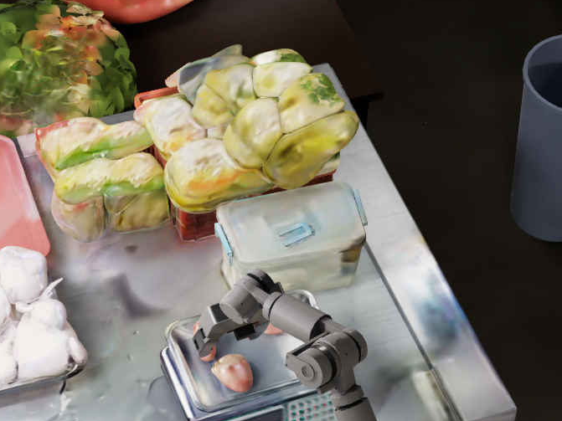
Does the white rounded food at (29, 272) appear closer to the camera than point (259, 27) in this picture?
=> yes
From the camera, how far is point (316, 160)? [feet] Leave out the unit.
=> 15.7
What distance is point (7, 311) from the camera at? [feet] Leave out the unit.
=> 15.1
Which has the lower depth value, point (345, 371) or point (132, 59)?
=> point (345, 371)
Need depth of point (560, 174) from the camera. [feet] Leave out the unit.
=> 19.3
